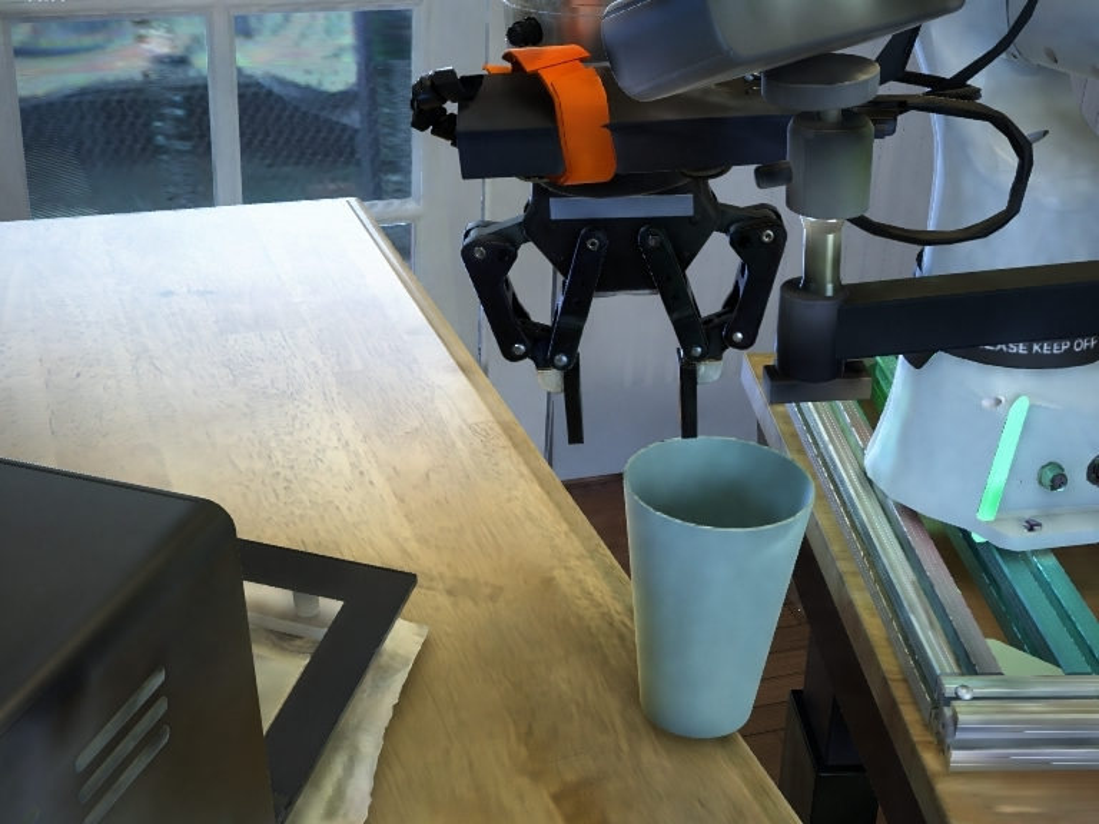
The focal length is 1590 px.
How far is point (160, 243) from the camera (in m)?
1.328
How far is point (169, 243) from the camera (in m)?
1.329
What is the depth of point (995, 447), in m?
0.977
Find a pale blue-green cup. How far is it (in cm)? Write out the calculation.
Pixel: (720, 521)
Opposite edges: (715, 436), (738, 729)
Span in the image = √((738 - 715)² + (729 - 436)²) = 294 px
Actual span ≈ 14.3 cm
Distance from the camera = focal length · actual span / span in the image = 1590 · 14.3 / 294 = 77.3 cm
